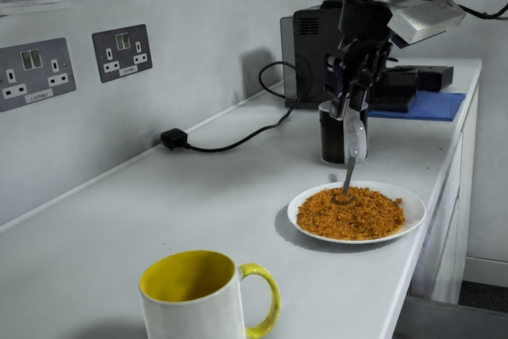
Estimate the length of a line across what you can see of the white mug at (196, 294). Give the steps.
Physical size ≈ 12.5 cm
Edge pixels: (139, 294), (279, 294)
Size in the image = 279 − 139 = 140 px
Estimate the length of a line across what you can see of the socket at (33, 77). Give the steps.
Physical size ≈ 8.6 cm
Edge pixels: (26, 43), (38, 101)
Size in the image = √((38 − 26)² + (101 − 43)²) = 59 px
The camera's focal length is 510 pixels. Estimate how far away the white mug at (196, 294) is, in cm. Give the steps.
Distance = focal length × physical size / size in the image = 510 × 12.5 / 140 = 45.5 cm
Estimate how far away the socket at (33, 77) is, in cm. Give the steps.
Distance = focal length × physical size / size in the image = 510 × 8.6 / 59 = 74.3 cm
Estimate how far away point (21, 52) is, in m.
0.75
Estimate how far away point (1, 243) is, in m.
0.70
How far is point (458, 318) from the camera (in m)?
0.72
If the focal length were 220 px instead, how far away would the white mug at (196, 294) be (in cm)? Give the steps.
Distance = focal length × physical size / size in the image = 220 × 12.5 / 140 = 19.6 cm
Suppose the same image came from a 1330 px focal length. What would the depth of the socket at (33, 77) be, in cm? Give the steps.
Distance = focal length × physical size / size in the image = 1330 × 8.6 / 59 = 193.9 cm
